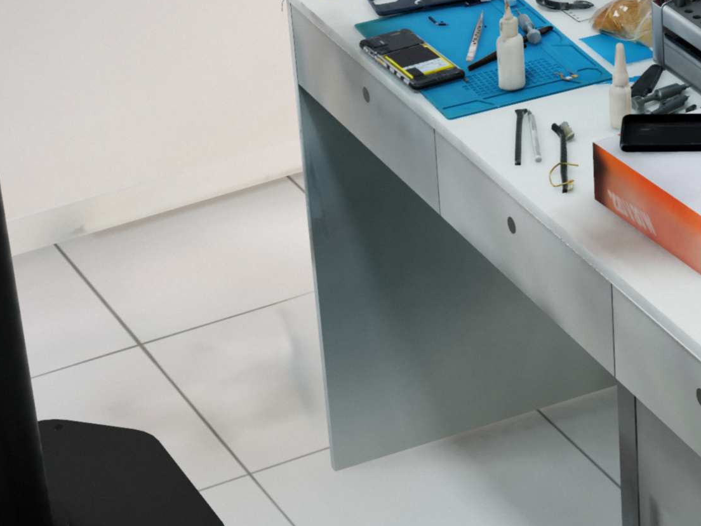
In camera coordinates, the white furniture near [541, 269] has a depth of 3.2 metres.
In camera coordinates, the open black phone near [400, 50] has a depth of 3.5 metres.
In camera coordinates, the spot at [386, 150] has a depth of 3.6 metres.
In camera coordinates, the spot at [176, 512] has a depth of 3.4 metres.
